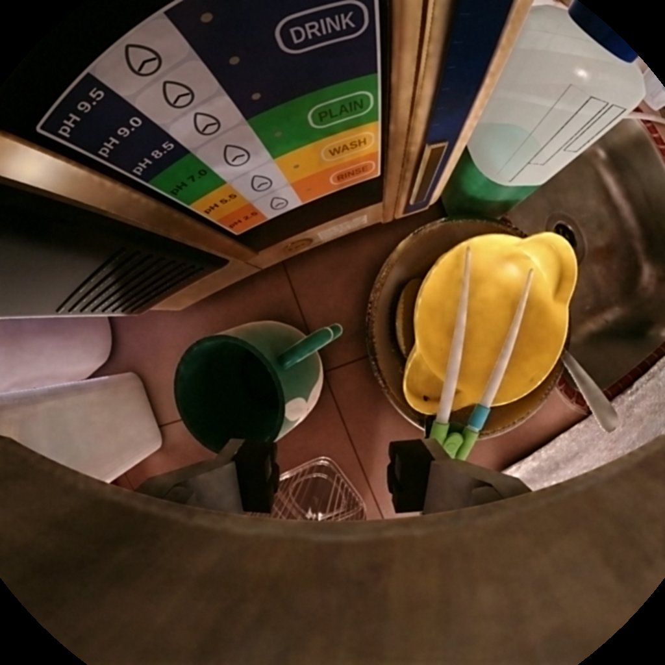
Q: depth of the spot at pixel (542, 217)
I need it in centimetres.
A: Depth: 33.3 cm.
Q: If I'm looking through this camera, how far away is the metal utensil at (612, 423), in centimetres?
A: I'd say 13.9 cm.
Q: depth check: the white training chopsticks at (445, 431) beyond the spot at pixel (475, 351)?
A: No.
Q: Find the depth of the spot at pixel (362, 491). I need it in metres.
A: About 0.225 m.
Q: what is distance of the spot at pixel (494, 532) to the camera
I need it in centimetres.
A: I'd say 2.7 cm.
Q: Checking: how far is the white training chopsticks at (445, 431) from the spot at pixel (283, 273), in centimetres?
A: About 16.9 cm.
